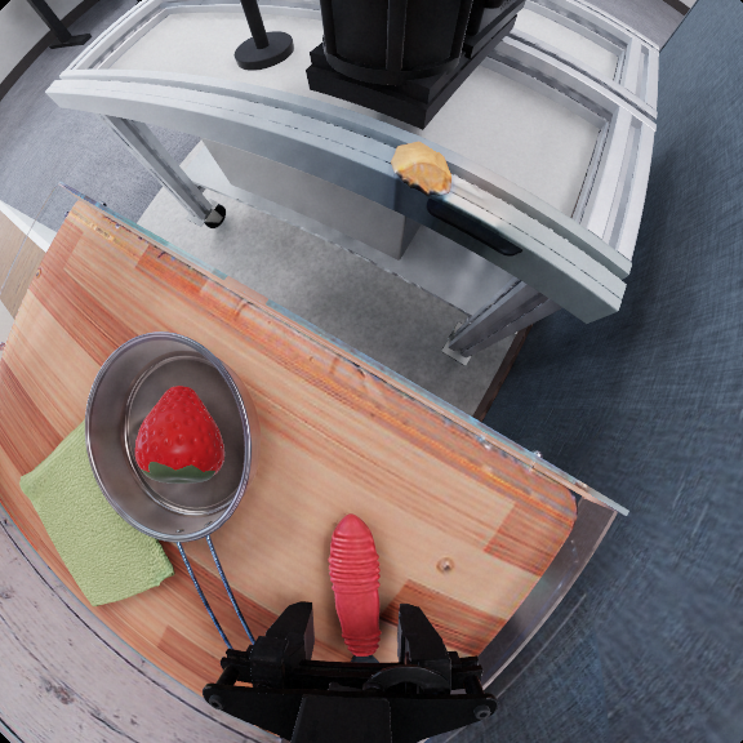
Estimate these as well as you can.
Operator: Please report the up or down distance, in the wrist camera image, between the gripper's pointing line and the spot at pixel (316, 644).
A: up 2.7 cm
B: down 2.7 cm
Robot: B: down 2.7 cm
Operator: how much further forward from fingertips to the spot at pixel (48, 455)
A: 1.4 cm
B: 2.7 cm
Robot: A: 1.4 cm
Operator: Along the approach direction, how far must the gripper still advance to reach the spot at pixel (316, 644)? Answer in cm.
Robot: 1.5 cm.
